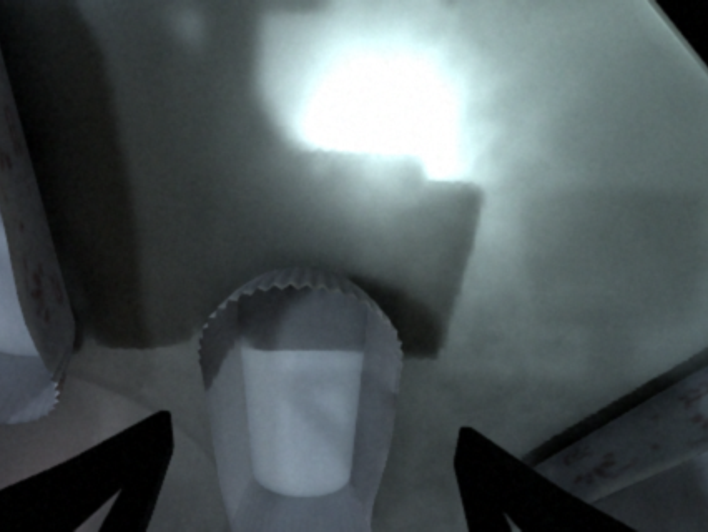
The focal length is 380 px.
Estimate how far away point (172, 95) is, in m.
0.10
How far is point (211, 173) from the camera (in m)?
0.12
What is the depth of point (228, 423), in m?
0.15
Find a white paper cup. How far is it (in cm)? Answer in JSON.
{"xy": [293, 363], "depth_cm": 15.1}
